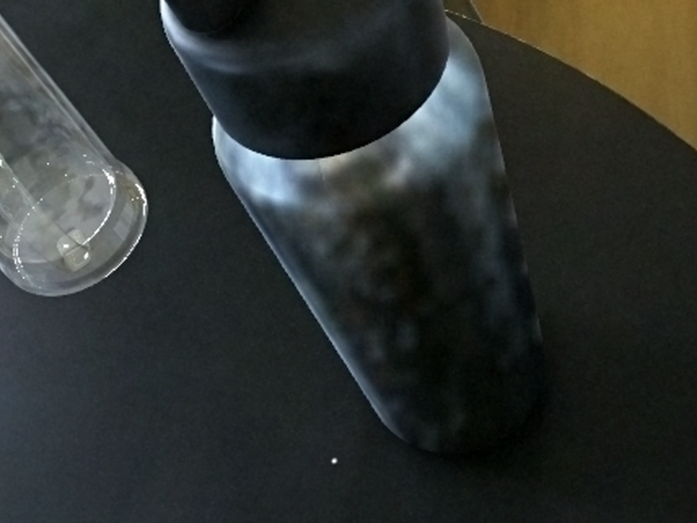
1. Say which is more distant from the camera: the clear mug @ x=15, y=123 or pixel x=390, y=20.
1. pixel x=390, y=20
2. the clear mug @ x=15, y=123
2
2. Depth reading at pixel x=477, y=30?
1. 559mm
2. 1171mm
1
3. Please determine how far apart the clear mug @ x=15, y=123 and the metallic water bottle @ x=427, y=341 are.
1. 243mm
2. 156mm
1
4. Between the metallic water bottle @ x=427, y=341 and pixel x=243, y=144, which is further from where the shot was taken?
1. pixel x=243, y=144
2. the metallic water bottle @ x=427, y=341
2
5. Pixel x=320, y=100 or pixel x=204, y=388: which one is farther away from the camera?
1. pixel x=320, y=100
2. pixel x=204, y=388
2
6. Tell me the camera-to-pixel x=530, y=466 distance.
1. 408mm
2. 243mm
1
